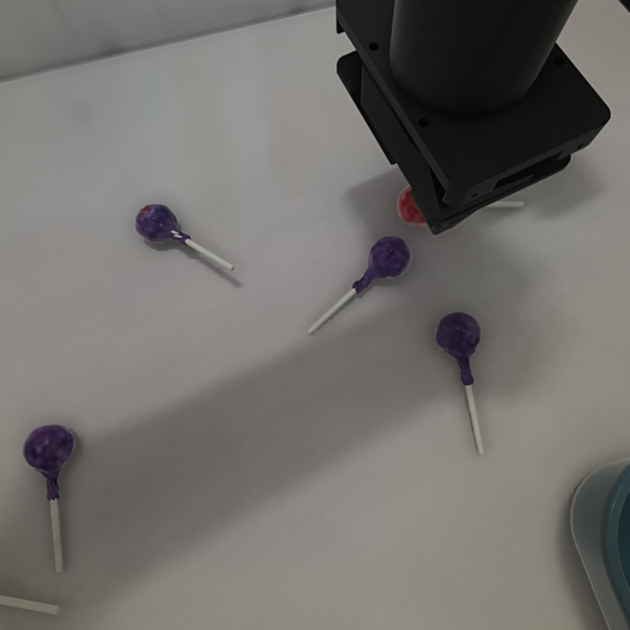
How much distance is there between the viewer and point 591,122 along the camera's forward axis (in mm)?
156

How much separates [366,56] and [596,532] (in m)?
0.232

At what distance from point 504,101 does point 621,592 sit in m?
0.199

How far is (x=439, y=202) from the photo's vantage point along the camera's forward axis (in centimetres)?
17.1

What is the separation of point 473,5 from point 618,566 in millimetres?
215

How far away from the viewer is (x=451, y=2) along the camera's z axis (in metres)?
0.124

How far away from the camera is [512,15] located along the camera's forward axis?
12.2 cm

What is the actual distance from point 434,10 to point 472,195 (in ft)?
0.198

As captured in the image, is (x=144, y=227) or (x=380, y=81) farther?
(x=144, y=227)

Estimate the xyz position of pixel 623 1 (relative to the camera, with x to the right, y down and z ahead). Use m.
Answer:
(0.119, -0.121, 0.169)

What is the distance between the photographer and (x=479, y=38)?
130 mm

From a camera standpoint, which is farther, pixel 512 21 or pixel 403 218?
pixel 403 218

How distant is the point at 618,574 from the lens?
18.0 cm

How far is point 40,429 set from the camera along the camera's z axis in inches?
10.01

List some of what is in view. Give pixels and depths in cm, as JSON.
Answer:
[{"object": "purple lollipop", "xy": [465, 338], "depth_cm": 24.7}]

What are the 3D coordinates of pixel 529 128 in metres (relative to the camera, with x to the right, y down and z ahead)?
(0.077, -0.067, 0.157)

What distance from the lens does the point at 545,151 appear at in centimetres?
15.5
